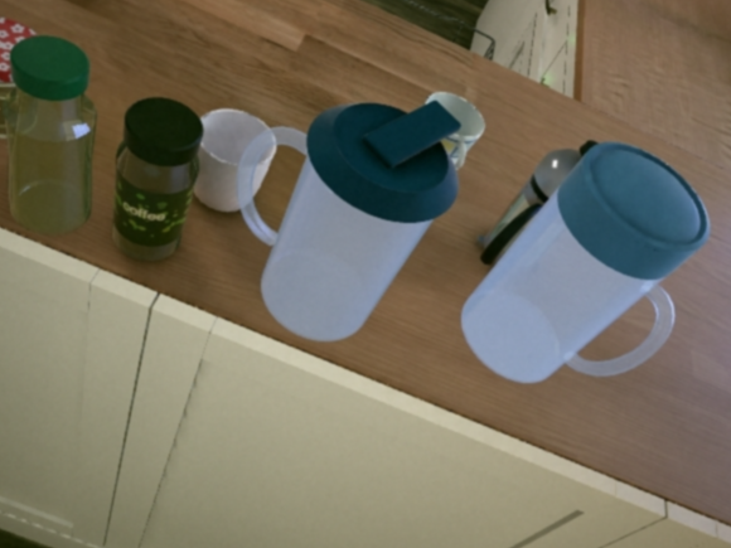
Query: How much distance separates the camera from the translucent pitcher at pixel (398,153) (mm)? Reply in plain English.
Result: Roughly 542 mm from the viewpoint.
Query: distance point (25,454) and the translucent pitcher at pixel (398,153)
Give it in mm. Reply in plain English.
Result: Just about 789 mm.
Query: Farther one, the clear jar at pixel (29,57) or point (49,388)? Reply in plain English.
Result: Point (49,388), I'd say.
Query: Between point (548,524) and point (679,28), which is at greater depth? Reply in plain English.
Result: The farther one is point (679,28).
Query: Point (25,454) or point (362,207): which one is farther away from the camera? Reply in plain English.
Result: That's point (25,454).
